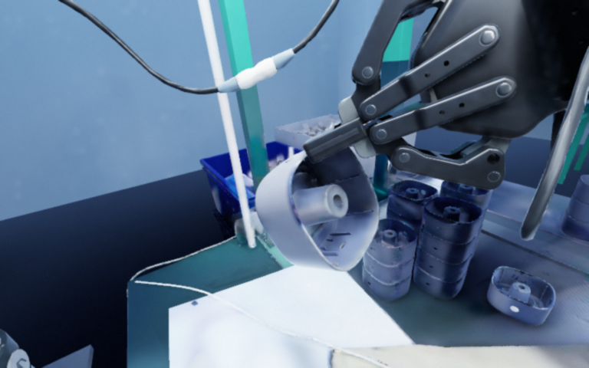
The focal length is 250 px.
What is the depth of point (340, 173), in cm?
20.7
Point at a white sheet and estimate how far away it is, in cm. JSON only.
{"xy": [274, 299], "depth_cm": 48.4}
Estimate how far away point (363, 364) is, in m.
0.364
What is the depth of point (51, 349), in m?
1.223
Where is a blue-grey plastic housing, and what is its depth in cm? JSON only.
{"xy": [322, 221], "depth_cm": 17.6}
